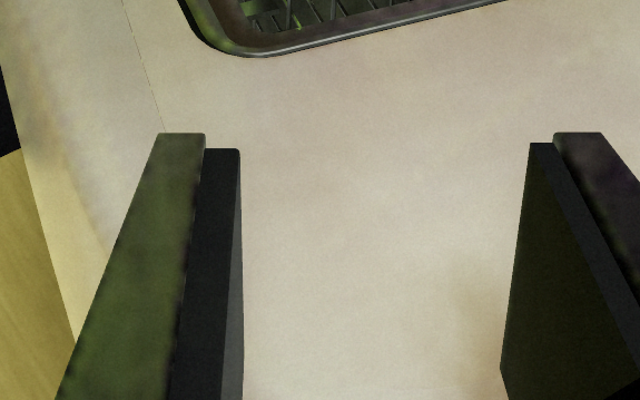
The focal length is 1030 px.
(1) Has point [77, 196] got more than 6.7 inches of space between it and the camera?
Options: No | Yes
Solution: No
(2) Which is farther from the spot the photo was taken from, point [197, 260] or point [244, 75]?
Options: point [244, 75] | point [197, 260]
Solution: point [244, 75]
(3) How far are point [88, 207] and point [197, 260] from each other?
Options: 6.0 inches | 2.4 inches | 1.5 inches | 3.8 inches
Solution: 2.4 inches
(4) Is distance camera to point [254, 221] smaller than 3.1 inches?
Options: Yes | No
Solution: No
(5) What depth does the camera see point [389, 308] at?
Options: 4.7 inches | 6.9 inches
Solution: 4.7 inches
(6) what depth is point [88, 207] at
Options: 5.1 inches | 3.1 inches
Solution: 5.1 inches
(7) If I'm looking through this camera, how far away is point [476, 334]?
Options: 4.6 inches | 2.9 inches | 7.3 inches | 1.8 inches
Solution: 4.6 inches
